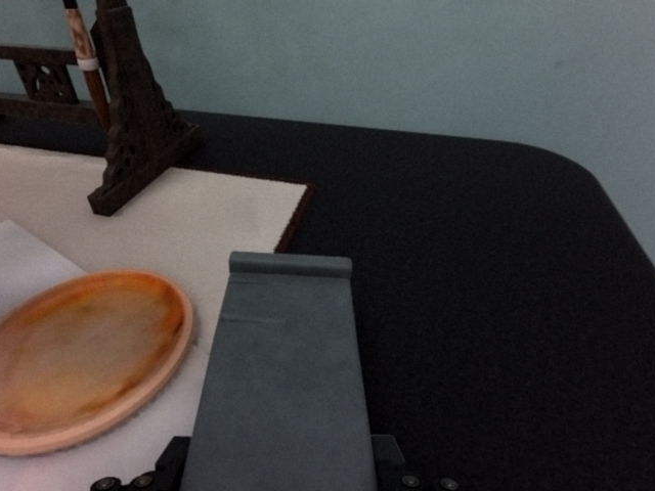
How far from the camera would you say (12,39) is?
20.00 inches

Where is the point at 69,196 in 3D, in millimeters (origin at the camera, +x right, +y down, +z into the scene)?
(-208, -39, 308)

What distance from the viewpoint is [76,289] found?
21.7 centimetres

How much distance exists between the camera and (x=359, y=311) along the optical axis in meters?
0.23

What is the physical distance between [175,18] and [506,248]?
1.416ft

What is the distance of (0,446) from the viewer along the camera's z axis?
0.14m

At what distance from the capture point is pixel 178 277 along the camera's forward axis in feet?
0.78

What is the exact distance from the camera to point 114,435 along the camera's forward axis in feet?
0.52

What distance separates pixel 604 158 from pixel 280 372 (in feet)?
1.48

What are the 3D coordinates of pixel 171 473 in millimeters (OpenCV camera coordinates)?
(-45, 66, 112)

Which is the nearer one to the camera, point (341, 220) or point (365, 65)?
point (341, 220)

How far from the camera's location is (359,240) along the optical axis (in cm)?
27.8

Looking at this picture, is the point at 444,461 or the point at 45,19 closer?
the point at 444,461

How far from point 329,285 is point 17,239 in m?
0.22

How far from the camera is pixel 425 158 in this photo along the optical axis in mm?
387

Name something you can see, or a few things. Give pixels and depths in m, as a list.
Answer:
- dark brown wooden brush rack [129, 168]: 0.302 m
- hanging brush [87, 58]: 0.273 m
- orange dish [0, 395]: 0.165 m

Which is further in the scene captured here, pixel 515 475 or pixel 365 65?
pixel 365 65

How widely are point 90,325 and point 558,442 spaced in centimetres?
22.5
